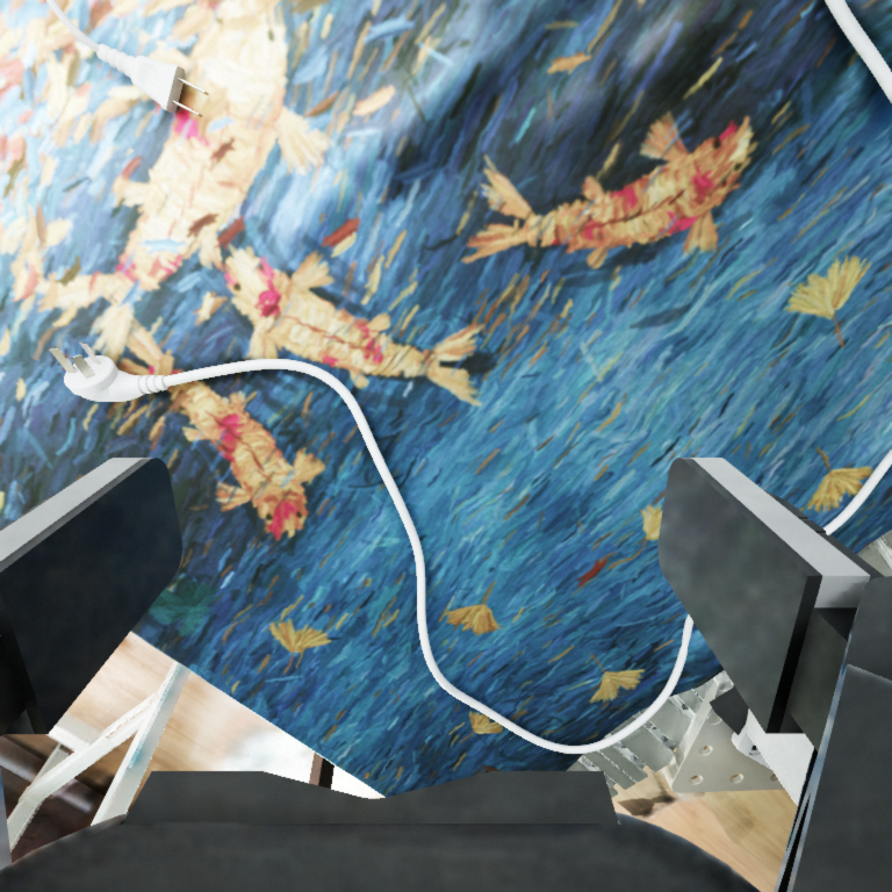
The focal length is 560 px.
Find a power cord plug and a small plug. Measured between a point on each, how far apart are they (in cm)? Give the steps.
Power cord plug: at (94, 371), depth ≈ 37.8 cm
Small plug: at (163, 86), depth ≈ 32.1 cm
Gap in the image plane ≈ 17.4 cm
Depth gap = 37.8 - 32.1 = 5.7 cm
Total distance = √(gap in the image plane² + depth gap²) = √(17.4² + 5.7²) = 18.3 cm
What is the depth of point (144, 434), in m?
0.418
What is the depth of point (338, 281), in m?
0.381
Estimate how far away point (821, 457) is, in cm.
46.0
